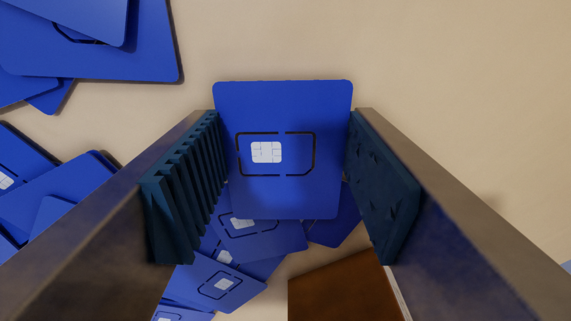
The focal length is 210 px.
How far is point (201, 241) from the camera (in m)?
0.12
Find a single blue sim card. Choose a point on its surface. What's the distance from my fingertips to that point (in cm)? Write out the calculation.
Where the fingertips would meet: at (283, 140), depth ≈ 7.7 cm
Single blue sim card: at (274, 197), depth ≈ 8.5 cm
Forward = object depth - fingertip depth = 8.5 - 7.7 = 0.8 cm
Right of the fingertips ≈ -0.4 cm
Down from the fingertips ≈ 2.2 cm
Straight-line distance = sqrt(forward^2 + right^2 + down^2) = sqrt(0.8^2 + (-0.4)^2 + 2.2^2) = 2.4 cm
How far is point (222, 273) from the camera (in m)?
0.13
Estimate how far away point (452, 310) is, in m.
0.03
